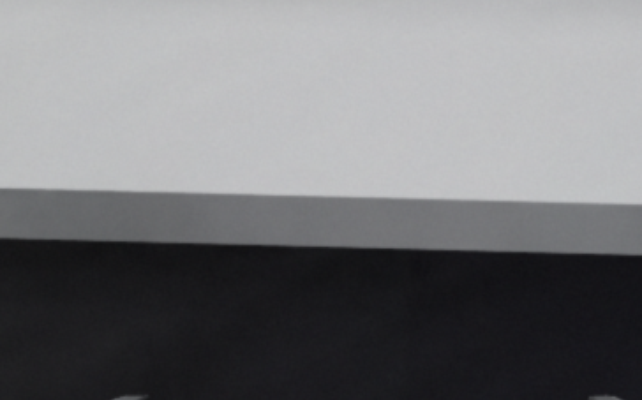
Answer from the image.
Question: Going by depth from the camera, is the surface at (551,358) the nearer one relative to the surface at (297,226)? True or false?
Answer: False

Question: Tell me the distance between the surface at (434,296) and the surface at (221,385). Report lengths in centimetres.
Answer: About 22.5 cm

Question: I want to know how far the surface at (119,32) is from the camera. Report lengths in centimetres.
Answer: About 34.5 cm

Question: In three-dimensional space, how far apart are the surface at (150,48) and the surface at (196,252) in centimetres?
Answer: About 86.2 cm

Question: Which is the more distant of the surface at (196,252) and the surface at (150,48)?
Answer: The surface at (196,252)

